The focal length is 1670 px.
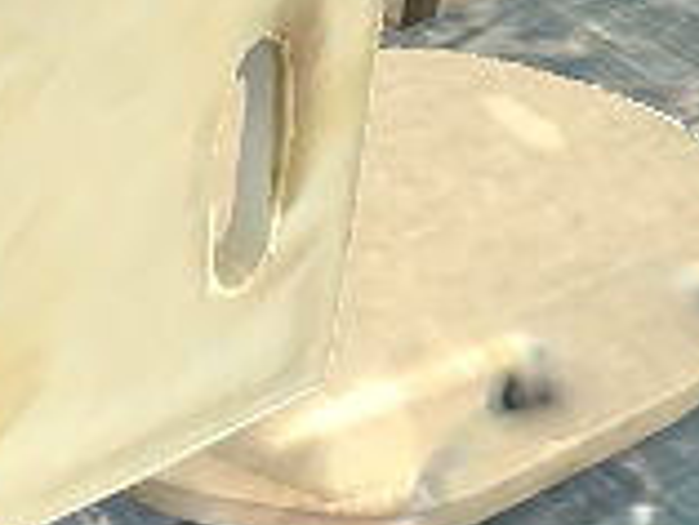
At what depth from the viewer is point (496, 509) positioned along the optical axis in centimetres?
65.8

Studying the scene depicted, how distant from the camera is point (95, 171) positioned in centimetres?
48.4

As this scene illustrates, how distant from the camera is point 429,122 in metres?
0.835

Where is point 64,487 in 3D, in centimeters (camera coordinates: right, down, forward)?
(-9.6, 7.6, 55.5)

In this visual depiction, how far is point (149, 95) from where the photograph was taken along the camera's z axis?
1.582ft

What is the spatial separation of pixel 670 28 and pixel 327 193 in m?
0.460

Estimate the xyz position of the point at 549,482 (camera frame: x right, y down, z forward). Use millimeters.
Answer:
(78, 87, 672)

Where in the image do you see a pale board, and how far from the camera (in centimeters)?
(15, 295), 49.0 centimeters

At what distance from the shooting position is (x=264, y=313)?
0.575 meters

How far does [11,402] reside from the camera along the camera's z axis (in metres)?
0.515

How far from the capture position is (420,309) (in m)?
0.723

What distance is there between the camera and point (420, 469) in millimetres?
648
